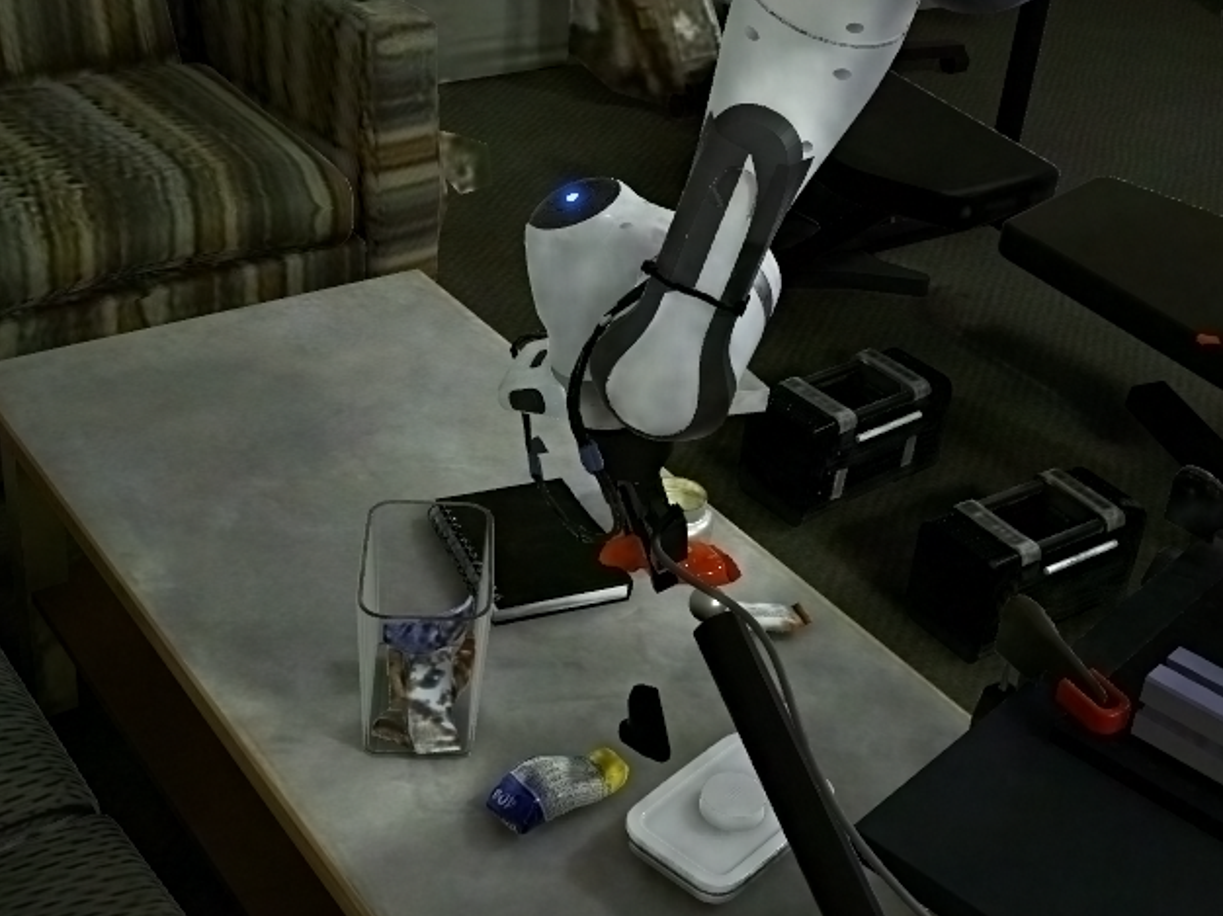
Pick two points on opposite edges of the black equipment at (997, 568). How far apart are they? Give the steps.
Physical span ≈ 35.4 cm
Edges: (906, 609), (1141, 506)
Apparent span = sqrt((1141 - 906)^2 + (609 - 506)^2) = 257 px
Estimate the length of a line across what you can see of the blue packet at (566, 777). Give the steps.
Physical span ≈ 11.3 cm
Edges: (490, 812), (617, 754)
Apparent span = sqrt((617 - 490)^2 + (812 - 754)^2) = 140 px
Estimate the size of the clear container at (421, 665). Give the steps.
Physical span ≈ 21.2 cm
Edges: (424, 500), (424, 759)
Apparent span = 759 - 500 = 259 px
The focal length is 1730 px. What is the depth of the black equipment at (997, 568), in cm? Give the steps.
Depth = focal length * physical span / apparent span = 1730 * 35.4 / 257 = 238.3 cm
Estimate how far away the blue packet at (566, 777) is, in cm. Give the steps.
Depth = focal length * physical span / apparent span = 1730 * 11.3 / 140 = 139.6 cm
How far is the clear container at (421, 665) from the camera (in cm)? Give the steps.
Depth = focal length * physical span / apparent span = 1730 * 21.2 / 259 = 141.6 cm
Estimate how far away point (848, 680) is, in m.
1.539
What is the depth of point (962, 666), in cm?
228.9
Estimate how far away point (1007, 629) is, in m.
1.103
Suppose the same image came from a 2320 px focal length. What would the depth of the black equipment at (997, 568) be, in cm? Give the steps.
Depth = focal length * physical span / apparent span = 2320 * 35.4 / 257 = 319.6 cm
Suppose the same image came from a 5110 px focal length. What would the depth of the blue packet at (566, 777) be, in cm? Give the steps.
Depth = focal length * physical span / apparent span = 5110 * 11.3 / 140 = 412.4 cm
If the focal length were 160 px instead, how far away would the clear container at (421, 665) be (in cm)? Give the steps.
Depth = focal length * physical span / apparent span = 160 * 21.2 / 259 = 13.1 cm
